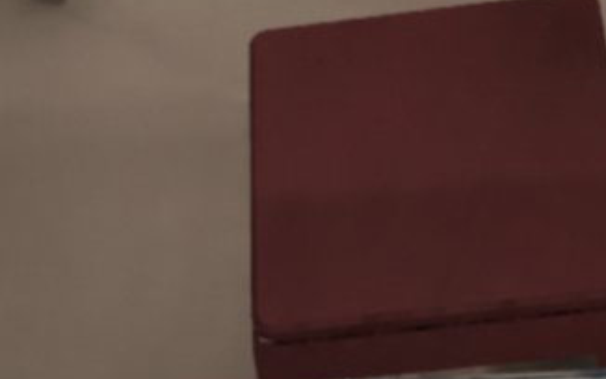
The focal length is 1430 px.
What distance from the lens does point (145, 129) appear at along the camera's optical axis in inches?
65.10

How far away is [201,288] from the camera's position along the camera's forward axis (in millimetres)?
1521

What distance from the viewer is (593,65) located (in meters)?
1.048

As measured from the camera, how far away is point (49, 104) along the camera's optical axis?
1698 millimetres

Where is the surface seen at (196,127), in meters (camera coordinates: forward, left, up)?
(1.643, 0.122, 0.071)

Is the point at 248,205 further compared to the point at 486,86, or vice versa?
the point at 248,205

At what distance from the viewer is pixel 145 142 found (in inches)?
64.68

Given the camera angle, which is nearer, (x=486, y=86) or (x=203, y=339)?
(x=486, y=86)

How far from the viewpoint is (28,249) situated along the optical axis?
158.7 centimetres

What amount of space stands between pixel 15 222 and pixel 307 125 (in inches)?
25.29

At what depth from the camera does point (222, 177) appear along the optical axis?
1.597 m

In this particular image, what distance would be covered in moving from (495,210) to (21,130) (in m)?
0.833

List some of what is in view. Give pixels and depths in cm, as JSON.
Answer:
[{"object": "red stool", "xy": [395, 123], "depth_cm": 105.0}]

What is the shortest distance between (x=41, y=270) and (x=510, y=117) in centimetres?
70.2

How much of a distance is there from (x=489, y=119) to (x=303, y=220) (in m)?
0.154

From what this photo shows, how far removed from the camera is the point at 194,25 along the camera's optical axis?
1729 mm

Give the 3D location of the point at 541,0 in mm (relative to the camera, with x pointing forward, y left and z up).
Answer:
(1090, -182, 144)
